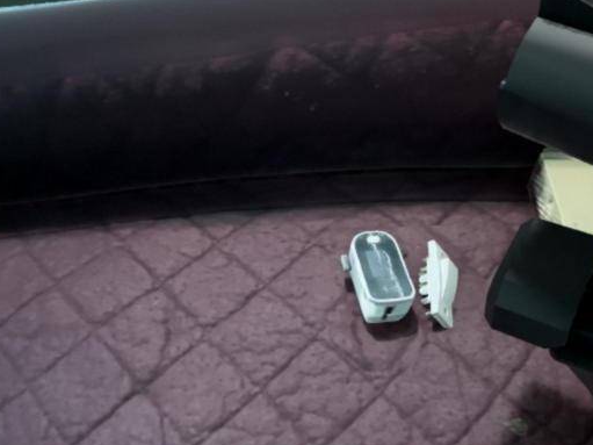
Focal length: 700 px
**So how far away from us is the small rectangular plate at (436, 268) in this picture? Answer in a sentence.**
The range from the camera to the small rectangular plate at (436, 268) is 458 mm.

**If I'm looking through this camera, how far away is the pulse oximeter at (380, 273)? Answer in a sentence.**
The camera sees the pulse oximeter at (380, 273) at a depth of 439 mm.

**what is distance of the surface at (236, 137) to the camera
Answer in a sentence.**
In camera coordinates, the surface at (236, 137) has a depth of 482 mm.

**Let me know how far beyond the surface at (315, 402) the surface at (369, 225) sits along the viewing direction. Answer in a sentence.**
The depth of the surface at (369, 225) minus the depth of the surface at (315, 402) comes out to 86 mm.

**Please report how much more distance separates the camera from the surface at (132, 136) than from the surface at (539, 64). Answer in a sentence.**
Seen from the camera, the surface at (132, 136) lies further off than the surface at (539, 64) by about 214 mm.

